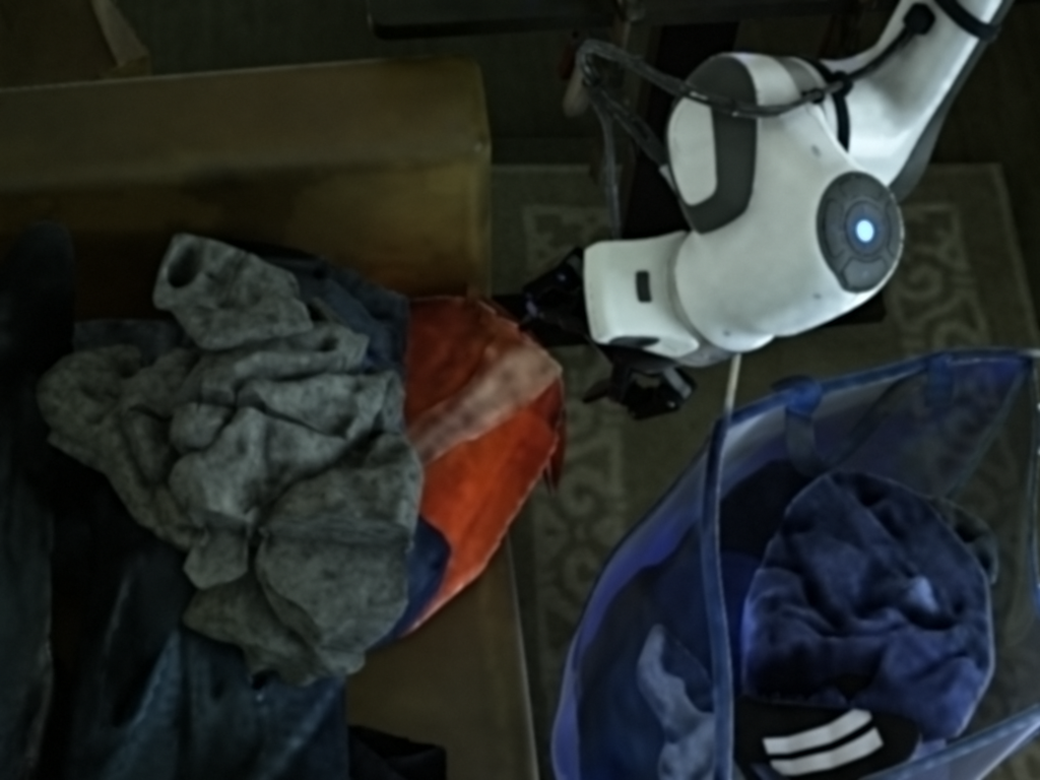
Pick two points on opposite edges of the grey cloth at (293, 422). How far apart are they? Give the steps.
Actual span ≈ 18.6 cm
Opposite edges: (176, 547), (366, 346)
Span in pixels = √((366 - 176)² + (547 - 346)²) = 277 px
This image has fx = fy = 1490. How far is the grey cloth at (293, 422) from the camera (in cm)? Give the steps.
Depth = focal length · actual span / span in pixels = 1490 · 18.6 / 277 = 100.1 cm
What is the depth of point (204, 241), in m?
1.005
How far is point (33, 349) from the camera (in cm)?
102.7
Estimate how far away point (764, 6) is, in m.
1.223
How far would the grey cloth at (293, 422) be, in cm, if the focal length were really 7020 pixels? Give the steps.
Depth = focal length · actual span / span in pixels = 7020 · 18.6 / 277 = 471.4 cm
